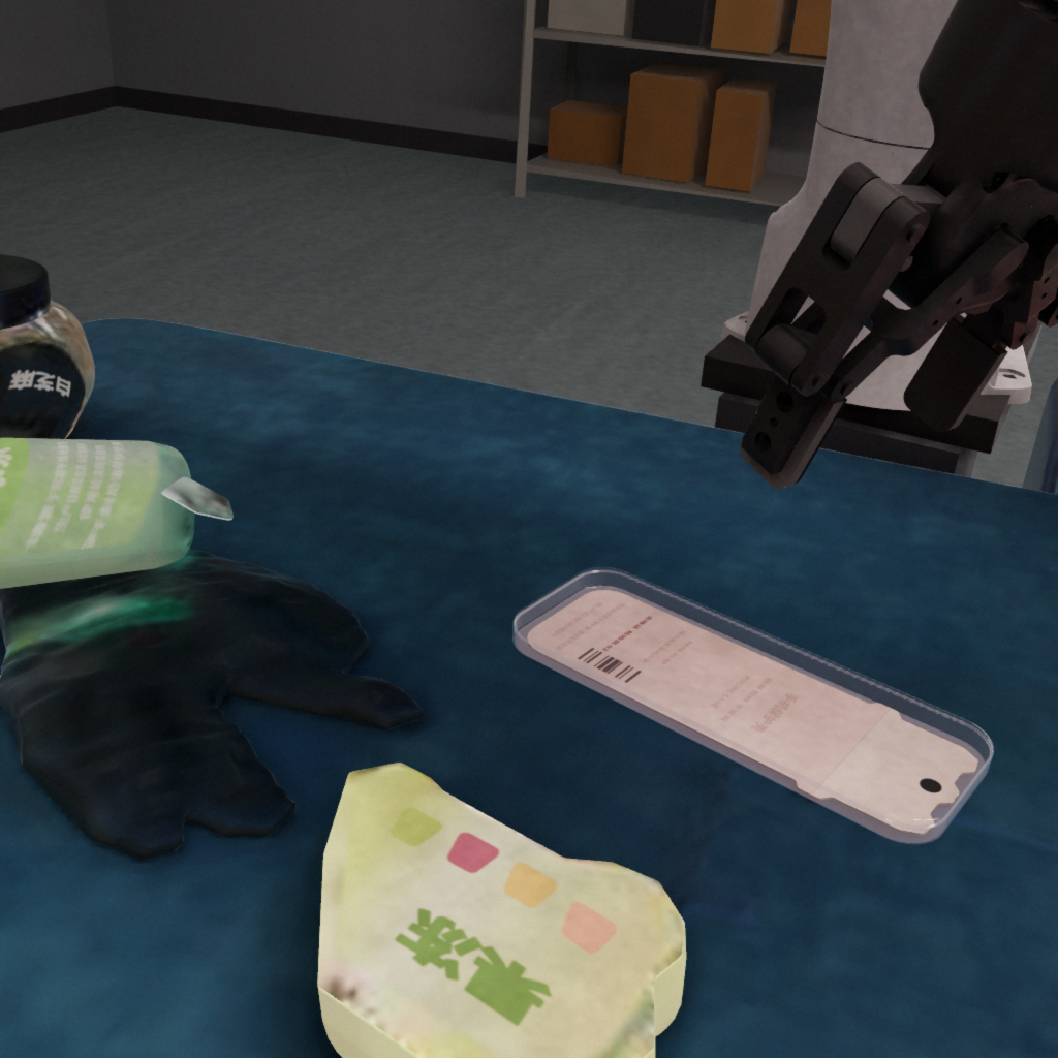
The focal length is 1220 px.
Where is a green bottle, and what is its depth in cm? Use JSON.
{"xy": [136, 510], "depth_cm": 45.4}
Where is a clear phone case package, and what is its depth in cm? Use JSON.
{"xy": [701, 668], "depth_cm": 45.8}
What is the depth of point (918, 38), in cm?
61.4
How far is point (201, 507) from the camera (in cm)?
45.1
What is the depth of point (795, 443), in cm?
37.7
